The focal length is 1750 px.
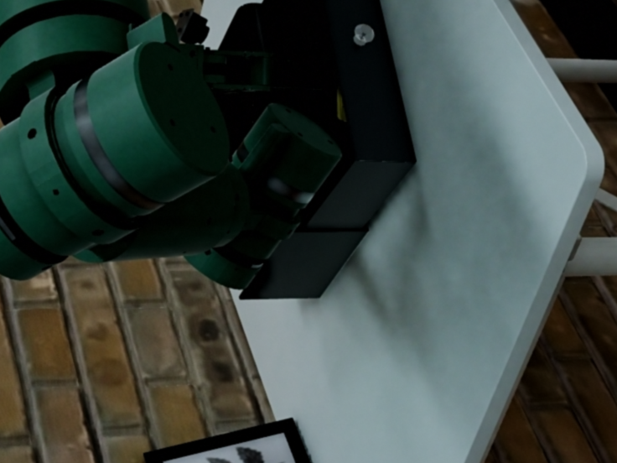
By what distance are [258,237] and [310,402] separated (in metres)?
0.422

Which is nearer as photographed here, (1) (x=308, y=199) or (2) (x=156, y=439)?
(1) (x=308, y=199)

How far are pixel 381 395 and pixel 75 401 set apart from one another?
14.81 inches

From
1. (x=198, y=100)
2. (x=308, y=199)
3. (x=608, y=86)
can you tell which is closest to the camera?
(x=198, y=100)

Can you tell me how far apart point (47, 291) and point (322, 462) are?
39.2 cm

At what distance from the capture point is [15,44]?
103.8 centimetres

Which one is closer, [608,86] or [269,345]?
[269,345]

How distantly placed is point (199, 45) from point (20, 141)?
1.623ft

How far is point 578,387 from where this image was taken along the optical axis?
6.417 feet

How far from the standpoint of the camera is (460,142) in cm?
139.9

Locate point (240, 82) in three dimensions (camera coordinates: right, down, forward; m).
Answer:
(-0.061, -0.133, 1.567)

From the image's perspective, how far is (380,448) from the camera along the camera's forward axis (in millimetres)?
1556

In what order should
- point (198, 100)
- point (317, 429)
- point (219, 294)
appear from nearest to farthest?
point (198, 100) → point (317, 429) → point (219, 294)

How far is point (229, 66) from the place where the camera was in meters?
1.517

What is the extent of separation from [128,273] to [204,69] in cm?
48.5

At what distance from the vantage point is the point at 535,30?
2547mm

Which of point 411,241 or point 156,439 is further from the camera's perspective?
point 156,439

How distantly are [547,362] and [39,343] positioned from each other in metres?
0.571

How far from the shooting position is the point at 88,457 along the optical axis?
1.722 m

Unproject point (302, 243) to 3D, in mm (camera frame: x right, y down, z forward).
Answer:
(-6, 11, 1574)

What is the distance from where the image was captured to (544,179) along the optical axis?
1270mm

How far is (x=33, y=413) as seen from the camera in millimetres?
1761

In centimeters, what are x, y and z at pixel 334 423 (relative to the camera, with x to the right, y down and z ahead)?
(2.5, 18.2, 165.7)
